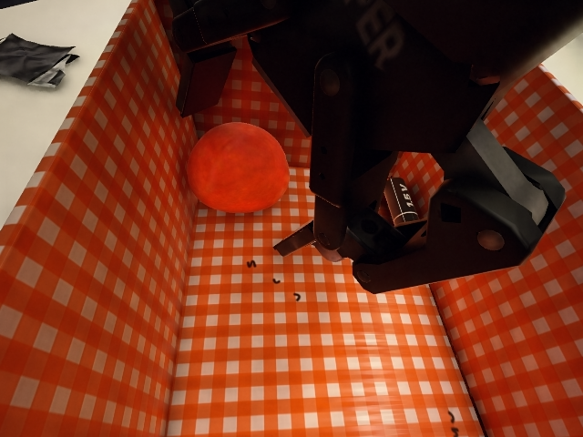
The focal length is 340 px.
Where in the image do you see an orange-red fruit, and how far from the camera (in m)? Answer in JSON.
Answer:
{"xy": [226, 155], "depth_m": 0.154}

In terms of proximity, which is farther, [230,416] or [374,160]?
[230,416]

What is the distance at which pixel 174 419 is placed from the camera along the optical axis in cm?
13.0

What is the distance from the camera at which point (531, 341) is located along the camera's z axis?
0.418 ft

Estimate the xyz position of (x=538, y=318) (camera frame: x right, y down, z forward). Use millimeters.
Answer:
(93, 38, 126)

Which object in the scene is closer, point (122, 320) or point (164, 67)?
point (122, 320)

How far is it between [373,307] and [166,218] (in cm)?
10.7

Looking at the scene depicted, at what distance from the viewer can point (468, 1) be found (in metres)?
0.044

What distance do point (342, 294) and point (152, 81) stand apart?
0.131 meters

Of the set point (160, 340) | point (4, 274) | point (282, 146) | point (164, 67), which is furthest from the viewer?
point (282, 146)

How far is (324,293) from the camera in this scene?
167 mm

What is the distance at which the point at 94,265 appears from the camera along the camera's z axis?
0.091 m

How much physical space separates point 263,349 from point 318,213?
71 mm

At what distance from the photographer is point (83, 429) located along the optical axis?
8.0cm

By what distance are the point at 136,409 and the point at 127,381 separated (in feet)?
0.037

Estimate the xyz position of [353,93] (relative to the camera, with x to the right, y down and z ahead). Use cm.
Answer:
(1.4, -2.9, 7.7)

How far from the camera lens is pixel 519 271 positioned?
0.447 feet

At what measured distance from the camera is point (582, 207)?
0.393 ft
